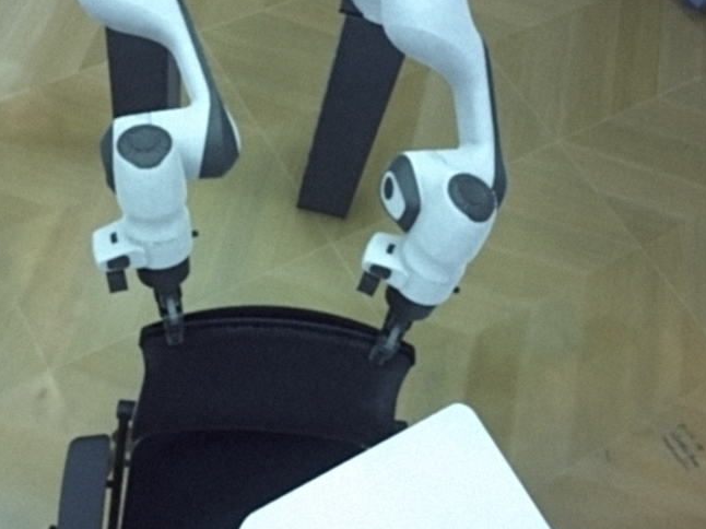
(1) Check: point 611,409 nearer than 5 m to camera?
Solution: Yes
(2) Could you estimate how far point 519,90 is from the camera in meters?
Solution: Approx. 2.71 m
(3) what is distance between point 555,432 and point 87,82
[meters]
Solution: Approx. 1.59 m
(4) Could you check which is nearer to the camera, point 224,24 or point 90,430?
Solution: Point 90,430
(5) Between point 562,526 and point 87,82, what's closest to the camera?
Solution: Point 562,526
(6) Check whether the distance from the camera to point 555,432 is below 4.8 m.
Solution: Yes
